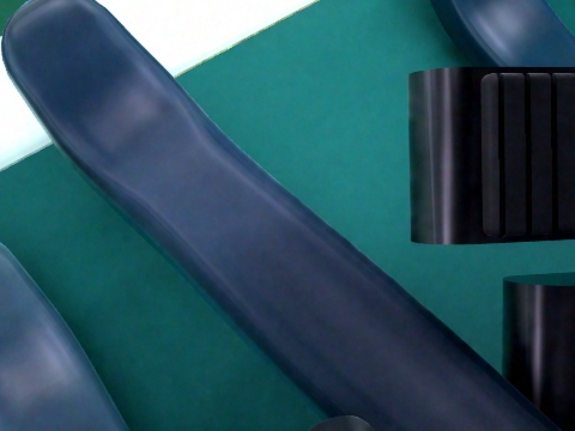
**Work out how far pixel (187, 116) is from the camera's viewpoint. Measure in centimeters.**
roughly 14.6 cm

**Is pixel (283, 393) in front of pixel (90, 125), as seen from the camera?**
no

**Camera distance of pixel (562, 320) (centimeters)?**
roughly 10.3 cm

